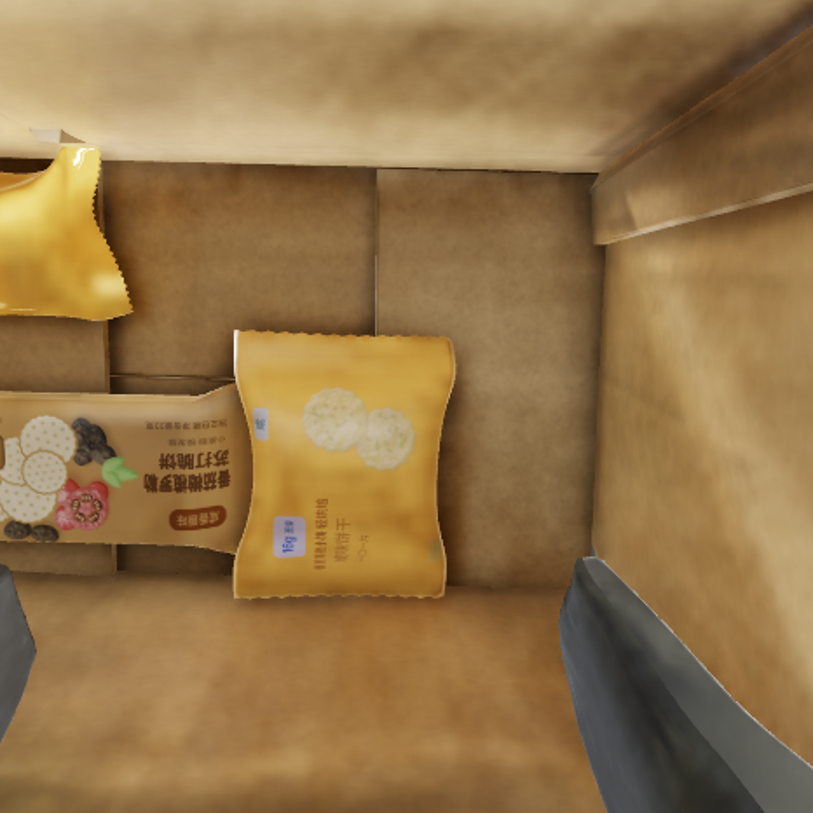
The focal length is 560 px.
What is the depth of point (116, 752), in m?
0.146
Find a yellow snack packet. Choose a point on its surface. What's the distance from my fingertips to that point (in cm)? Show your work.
Where the fingertips would meet: pixel (295, 603), depth ≈ 9.1 cm
Yellow snack packet: pixel (363, 400), depth ≈ 19.4 cm
Ahead = object depth - fingertip depth = 19.4 - 9.1 = 10.3 cm
Right of the fingertips ≈ 1.2 cm
Down from the fingertips ≈ -2.3 cm
Total distance = √(ahead² + right² + down²) = √(10.3² + 1.2² + (-2.3)²) = 10.6 cm
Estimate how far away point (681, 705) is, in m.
0.062
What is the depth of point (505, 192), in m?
0.201
